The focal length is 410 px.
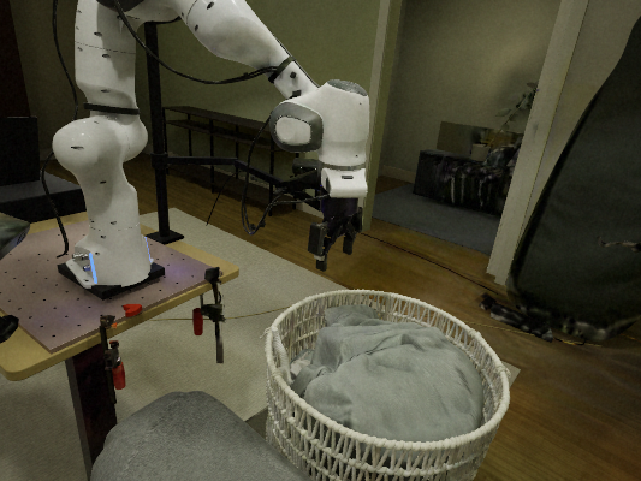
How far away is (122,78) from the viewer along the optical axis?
2.730 feet

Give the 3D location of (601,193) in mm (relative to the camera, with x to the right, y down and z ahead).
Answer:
(1468, -248, 2170)

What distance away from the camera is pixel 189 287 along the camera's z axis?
3.503 ft

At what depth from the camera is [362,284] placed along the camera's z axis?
274.0cm

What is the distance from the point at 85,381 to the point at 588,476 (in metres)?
1.721

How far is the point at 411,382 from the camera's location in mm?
812

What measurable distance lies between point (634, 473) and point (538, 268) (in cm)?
110.0

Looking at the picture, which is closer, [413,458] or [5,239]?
[5,239]

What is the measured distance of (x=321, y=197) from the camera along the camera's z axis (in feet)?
2.448

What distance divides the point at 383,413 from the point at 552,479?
46.19 inches

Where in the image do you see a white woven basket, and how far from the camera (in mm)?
(496, 373), 905 mm

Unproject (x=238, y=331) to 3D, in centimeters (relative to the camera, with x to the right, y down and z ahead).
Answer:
(-42.6, 47.2, 214.2)

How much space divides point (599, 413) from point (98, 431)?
6.494ft

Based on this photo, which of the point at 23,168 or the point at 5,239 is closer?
the point at 5,239

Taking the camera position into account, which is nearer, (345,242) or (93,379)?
(345,242)

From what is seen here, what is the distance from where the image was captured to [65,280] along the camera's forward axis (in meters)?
1.042

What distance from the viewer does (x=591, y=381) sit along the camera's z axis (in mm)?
2022

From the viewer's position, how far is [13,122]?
1.355 metres
